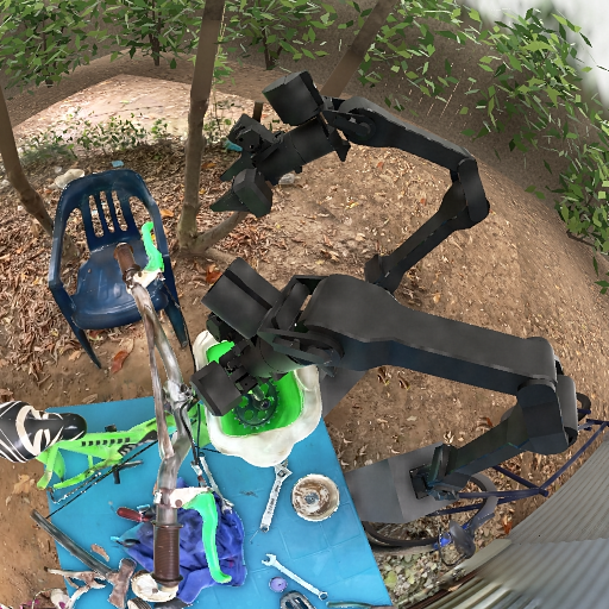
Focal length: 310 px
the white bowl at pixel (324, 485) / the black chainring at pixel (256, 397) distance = 35.2 cm
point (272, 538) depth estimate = 55.5 cm
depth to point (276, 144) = 38.8 cm
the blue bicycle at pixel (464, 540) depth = 63.2 cm
